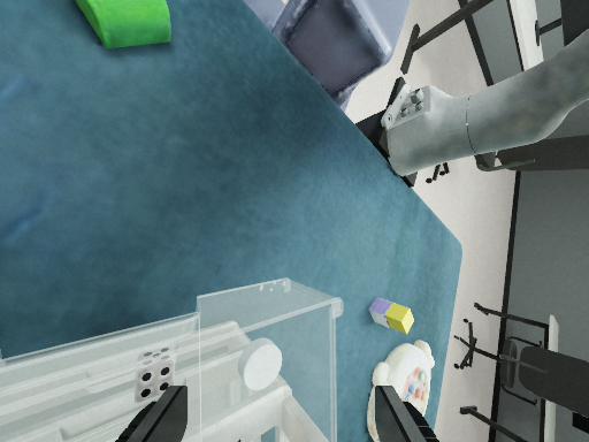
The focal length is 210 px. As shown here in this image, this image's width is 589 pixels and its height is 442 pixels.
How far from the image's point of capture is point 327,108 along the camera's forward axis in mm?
367

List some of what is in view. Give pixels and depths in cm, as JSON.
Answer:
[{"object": "purple cube", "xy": [375, 307], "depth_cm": 42.9}, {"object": "yellow cube", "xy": [399, 321], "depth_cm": 38.1}]

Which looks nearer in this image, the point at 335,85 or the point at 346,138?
the point at 346,138

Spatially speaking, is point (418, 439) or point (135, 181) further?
point (135, 181)

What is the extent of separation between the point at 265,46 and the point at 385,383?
65.5cm

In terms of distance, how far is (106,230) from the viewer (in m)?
0.199

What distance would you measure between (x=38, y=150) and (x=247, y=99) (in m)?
0.216

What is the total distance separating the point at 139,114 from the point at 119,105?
0.017 meters

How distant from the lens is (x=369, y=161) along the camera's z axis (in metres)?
0.437

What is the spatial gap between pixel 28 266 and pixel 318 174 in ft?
1.122

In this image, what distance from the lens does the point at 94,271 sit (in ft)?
0.639

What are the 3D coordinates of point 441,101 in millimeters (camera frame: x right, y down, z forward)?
(285, -231, 399)

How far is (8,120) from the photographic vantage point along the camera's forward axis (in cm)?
16.6

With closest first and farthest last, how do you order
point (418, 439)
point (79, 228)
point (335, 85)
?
point (418, 439) → point (79, 228) → point (335, 85)

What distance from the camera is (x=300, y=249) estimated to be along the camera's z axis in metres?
0.333

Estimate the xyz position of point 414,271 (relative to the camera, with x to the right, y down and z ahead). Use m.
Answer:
(0.321, 0.134, 0.548)

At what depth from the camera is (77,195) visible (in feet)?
0.618

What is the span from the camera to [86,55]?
19.2cm
